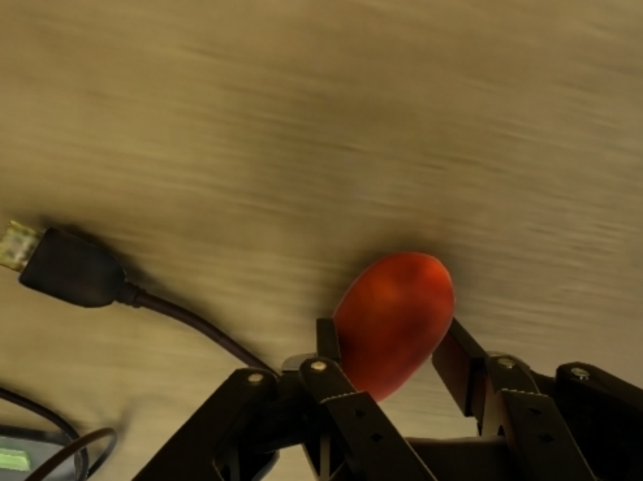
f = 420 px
the pale green sticky note located at [4, 455] ahead of fingertips along the tool axis: 68 mm.
fingertip-to-pale green sticky note located at [4, 455] lateral offset: 221 mm left.
wrist cam up-down from the gripper's centerline to the pale green sticky note located at [4, 455]: 113 mm down.
